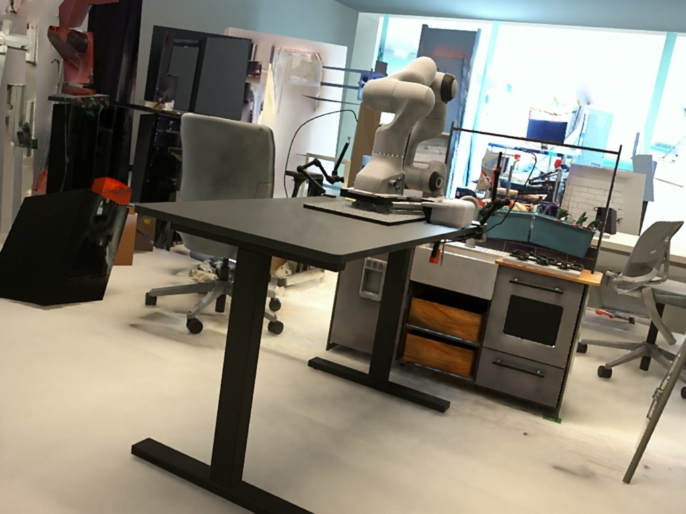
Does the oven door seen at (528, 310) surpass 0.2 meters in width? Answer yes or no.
Yes
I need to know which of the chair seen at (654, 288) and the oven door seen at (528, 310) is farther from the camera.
The chair is the more distant one.
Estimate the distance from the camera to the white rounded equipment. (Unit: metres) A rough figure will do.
2.2 meters.
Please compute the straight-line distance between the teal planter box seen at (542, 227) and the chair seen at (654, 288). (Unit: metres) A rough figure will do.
Roughly 0.8 meters.
